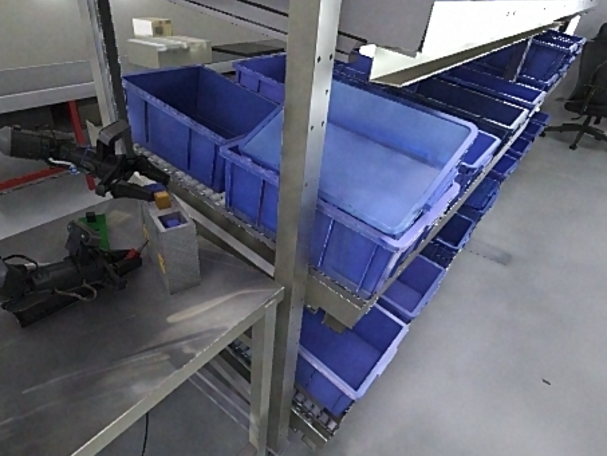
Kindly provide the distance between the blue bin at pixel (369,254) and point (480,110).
Roughly 1.277m
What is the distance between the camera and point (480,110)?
Roughly 1.701m
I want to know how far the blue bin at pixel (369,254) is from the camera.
Roughly 0.742m
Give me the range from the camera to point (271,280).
Roughly 0.781m
